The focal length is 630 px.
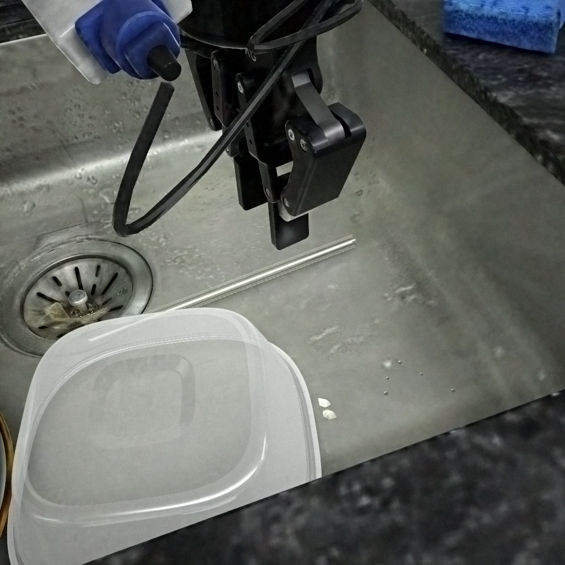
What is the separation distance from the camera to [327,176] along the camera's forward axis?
0.932ft

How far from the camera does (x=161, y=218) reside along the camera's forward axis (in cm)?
51.7

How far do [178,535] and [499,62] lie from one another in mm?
314

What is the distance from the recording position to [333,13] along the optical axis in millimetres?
251

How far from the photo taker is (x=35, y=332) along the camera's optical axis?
459 mm

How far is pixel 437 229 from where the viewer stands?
450mm

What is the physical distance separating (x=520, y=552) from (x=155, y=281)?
0.346m

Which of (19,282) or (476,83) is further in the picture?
(19,282)

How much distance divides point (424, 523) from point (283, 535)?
0.043m

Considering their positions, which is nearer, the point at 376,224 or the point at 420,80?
the point at 420,80

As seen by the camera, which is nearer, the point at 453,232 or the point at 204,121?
the point at 453,232

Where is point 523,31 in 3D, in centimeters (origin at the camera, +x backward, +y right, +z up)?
(-36.3, 13.9, 14.5)

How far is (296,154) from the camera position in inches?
10.80

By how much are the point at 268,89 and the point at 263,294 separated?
0.259 metres

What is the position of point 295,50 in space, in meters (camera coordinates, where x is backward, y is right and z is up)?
(-0.209, 0.004, 0.077)

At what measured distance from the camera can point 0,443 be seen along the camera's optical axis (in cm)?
35.6

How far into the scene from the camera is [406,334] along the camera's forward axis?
420mm

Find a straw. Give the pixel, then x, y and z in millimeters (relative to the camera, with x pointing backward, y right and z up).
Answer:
(336, 245), at (-467, 40, 27)
